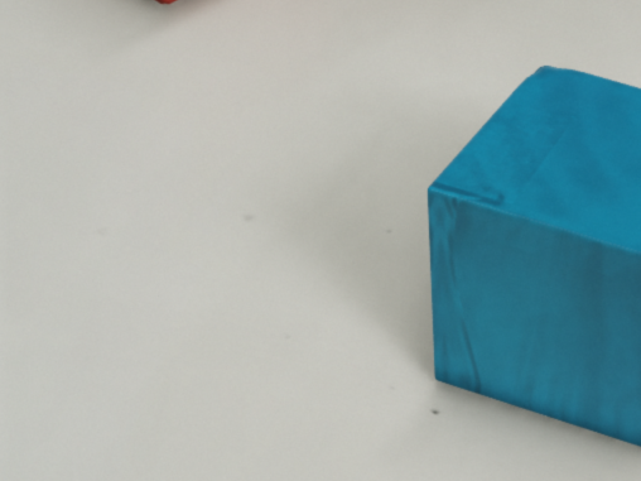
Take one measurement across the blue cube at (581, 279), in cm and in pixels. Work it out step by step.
Physical span ~ 6.9 cm
Edges: (543, 415), (637, 87)
Span in the image = sqrt((637 - 543)**2 + (415 - 87)**2) = 341 px
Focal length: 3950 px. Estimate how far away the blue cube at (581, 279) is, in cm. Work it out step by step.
Depth = focal length * physical span / span in the image = 3950 * 6.9 / 341 = 79.9 cm
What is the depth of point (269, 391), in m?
0.80
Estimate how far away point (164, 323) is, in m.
0.82
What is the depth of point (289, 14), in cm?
91.0
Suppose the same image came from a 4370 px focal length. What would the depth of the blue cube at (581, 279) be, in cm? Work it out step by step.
Depth = focal length * physical span / span in the image = 4370 * 6.9 / 341 = 88.4 cm
